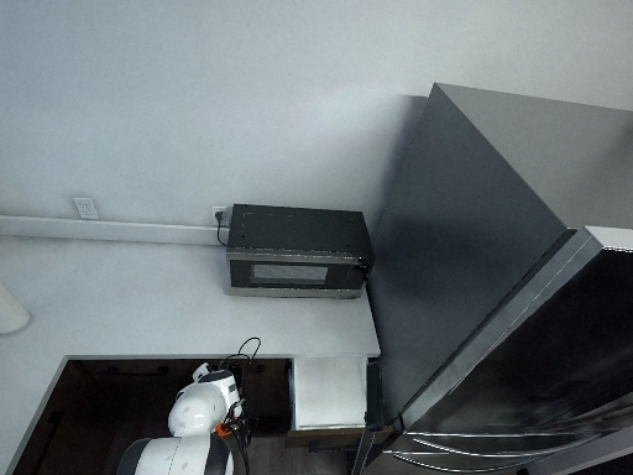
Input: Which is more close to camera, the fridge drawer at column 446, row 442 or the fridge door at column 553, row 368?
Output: the fridge door
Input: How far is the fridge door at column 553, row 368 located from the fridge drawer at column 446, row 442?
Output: around 62.8cm
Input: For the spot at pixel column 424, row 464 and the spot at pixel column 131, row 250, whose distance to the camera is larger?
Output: the spot at pixel column 131, row 250
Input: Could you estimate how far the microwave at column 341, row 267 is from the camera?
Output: around 135.7cm
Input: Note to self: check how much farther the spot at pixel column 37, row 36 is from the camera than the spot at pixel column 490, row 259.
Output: around 25.8cm
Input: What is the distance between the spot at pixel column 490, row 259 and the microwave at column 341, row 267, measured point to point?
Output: around 68.1cm
